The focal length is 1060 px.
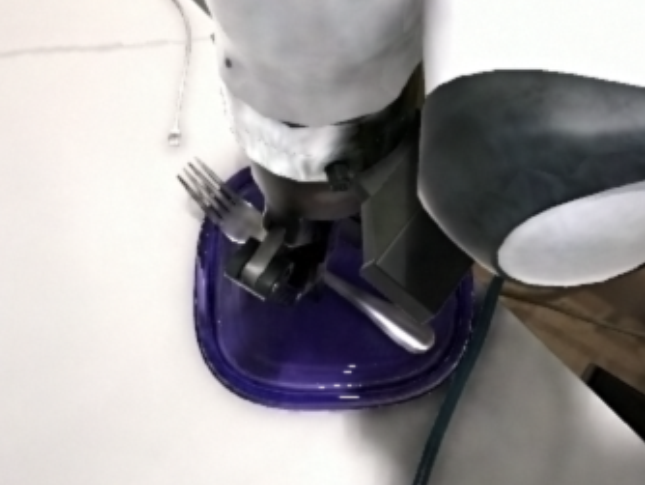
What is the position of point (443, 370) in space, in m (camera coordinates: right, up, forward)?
(0.072, -0.076, 0.637)

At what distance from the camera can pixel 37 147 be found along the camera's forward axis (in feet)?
2.352

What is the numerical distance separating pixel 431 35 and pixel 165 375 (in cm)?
34.5

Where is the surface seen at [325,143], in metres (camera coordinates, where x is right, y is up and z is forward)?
(0.001, 0.041, 0.438)

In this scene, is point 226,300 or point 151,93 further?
point 151,93

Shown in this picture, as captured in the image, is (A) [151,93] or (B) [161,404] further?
(A) [151,93]

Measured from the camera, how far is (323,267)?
0.594m

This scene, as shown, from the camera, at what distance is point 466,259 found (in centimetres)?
45.3

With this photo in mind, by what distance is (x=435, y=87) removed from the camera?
1.168ft

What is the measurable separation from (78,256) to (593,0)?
1.427 ft

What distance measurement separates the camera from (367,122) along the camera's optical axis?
0.431 m

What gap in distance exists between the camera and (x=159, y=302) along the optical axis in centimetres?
66.9

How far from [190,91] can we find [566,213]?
0.459 meters

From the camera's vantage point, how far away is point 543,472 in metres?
0.620

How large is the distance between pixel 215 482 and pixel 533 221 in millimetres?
352

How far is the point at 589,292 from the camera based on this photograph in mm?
1660

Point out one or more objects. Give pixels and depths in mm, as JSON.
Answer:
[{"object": "fork", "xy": [392, 325], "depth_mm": 653}]

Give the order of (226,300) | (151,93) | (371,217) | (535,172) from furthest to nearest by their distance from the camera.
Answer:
(151,93), (226,300), (371,217), (535,172)
